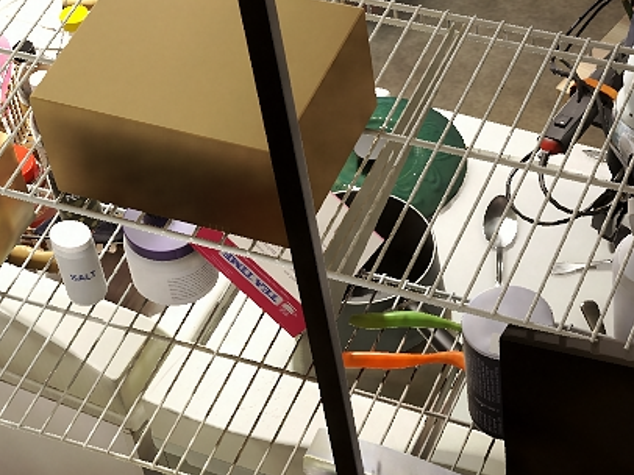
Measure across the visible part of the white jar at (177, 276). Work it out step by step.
Real size ≈ 9.2 cm
Endpoints: (129, 267), (215, 284)
Size in the image = √((215 − 129)² + (284 − 267)²) = 88 px
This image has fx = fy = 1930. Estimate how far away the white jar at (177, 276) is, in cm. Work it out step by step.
Distance = focal length × real size / size in the image = 1930 × 9.2 / 88 = 201.8 cm
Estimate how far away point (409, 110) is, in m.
1.635
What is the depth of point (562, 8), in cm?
401.1
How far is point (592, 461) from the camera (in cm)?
151.5
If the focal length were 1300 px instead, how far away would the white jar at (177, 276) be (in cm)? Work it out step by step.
Distance = focal length × real size / size in the image = 1300 × 9.2 / 88 = 135.9 cm
